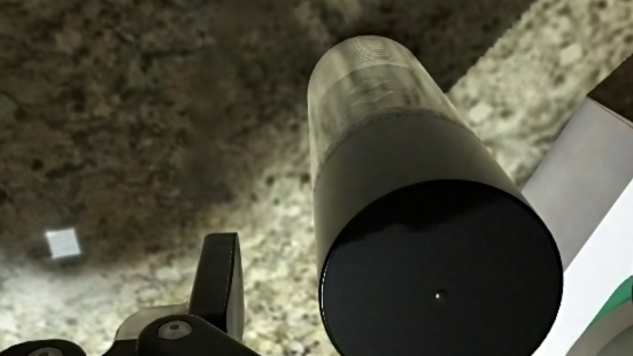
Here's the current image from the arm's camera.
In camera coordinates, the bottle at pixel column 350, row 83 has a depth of 9 in.
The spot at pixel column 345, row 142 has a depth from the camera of 7 in.
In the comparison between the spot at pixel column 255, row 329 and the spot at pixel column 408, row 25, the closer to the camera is the spot at pixel column 408, row 25.
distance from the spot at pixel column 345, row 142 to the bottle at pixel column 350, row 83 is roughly 2 in
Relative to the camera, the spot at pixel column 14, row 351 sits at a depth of 4 in.
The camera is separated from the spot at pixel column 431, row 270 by 6 in.
